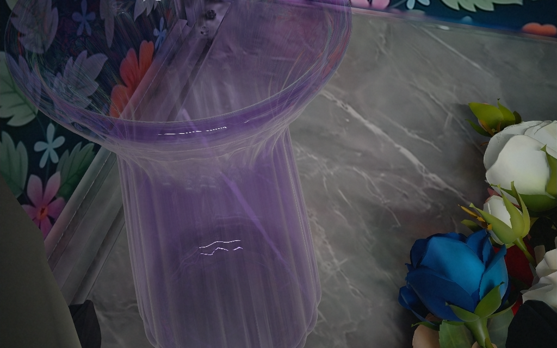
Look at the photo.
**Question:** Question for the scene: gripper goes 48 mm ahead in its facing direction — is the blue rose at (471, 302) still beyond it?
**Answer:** yes

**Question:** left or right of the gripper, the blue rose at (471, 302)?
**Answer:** right

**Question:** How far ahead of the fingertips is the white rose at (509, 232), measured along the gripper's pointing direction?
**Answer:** 114 mm

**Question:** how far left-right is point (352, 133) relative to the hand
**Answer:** 52 mm right

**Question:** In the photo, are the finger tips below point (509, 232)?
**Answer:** yes

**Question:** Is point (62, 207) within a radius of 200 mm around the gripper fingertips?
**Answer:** no

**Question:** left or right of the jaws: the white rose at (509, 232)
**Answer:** right

